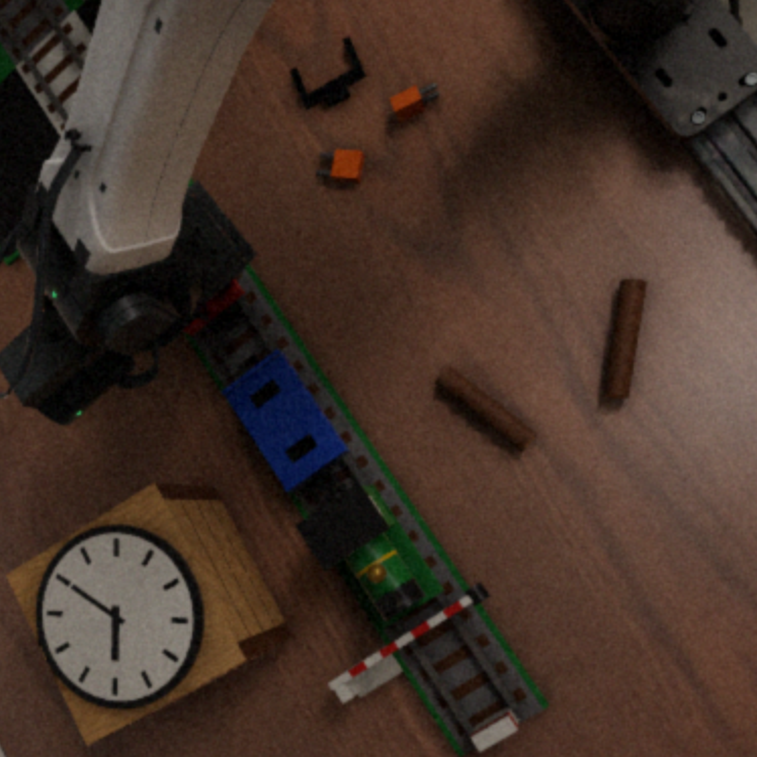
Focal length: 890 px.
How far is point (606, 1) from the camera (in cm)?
51.1
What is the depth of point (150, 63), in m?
0.36
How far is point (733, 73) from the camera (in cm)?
59.9
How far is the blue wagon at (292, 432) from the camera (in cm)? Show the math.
Physical size ≈ 12.6 cm
Edge pixels: (244, 360), (330, 489)
Apparent size = √((330 - 244)² + (489 - 360)²) = 155 px
Depth = focal length · physical size / apparent size = 890 · 12.6 / 155 = 72.3 cm
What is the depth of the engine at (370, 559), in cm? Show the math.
Physical size ≈ 10.9 cm
Edge pixels: (326, 494), (406, 613)
Apparent size = √((406 - 326)² + (613 - 494)²) = 143 px
Depth = focal length · physical size / apparent size = 890 · 10.9 / 143 = 67.8 cm
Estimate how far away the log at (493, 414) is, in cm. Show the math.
Physical size ≈ 8.5 cm
Edge pixels: (441, 373), (529, 443)
Apparent size = √((529 - 441)² + (443 - 373)²) = 112 px
Depth = focal length · physical size / apparent size = 890 · 8.5 / 112 = 67.5 cm
